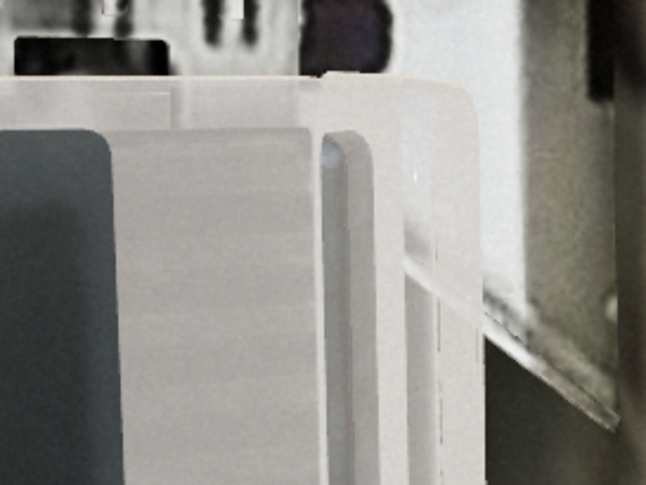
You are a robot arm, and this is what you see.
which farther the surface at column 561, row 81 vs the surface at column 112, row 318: surface at column 561, row 81
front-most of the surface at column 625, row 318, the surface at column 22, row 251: surface at column 22, row 251
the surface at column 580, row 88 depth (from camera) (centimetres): 25.1
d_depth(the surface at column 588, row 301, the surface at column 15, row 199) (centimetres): 7.1
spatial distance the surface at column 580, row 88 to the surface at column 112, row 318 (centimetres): 9.6
